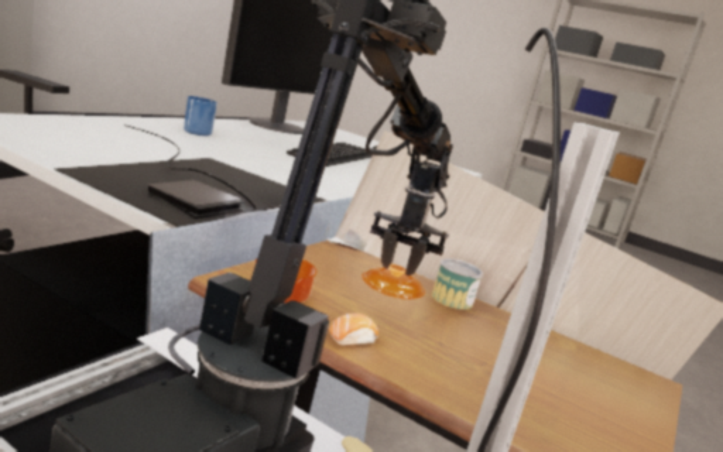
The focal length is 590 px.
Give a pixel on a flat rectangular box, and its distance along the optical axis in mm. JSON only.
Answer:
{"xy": [206, 202], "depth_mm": 1011}

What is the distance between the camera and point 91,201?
1006 millimetres

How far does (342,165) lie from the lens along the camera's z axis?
66.05 inches

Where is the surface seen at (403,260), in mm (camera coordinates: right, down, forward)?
(71, 59, 1014)

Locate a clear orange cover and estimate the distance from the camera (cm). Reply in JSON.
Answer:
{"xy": [407, 286], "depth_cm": 76.0}

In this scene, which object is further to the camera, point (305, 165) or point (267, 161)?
point (267, 161)

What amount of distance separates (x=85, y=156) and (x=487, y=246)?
81.6 centimetres

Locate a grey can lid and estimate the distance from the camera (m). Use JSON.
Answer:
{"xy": [468, 267], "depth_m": 0.931}

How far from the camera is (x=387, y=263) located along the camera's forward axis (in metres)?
0.780

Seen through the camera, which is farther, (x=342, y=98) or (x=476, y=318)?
(x=476, y=318)

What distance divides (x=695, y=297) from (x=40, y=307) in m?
1.174

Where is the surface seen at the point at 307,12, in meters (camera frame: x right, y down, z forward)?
(-0.179, -0.705, 1.947)

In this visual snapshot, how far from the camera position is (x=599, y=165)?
292 mm

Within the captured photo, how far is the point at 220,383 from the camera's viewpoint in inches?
18.48

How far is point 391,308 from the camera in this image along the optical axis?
2.759 feet

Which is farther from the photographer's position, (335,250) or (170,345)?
(335,250)

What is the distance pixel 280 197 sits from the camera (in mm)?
1210

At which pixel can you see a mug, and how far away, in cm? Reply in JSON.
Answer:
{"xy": [202, 115], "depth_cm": 161.0}

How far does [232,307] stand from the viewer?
48.6 centimetres

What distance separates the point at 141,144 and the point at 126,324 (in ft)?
1.527

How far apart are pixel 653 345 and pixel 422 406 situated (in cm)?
39.7
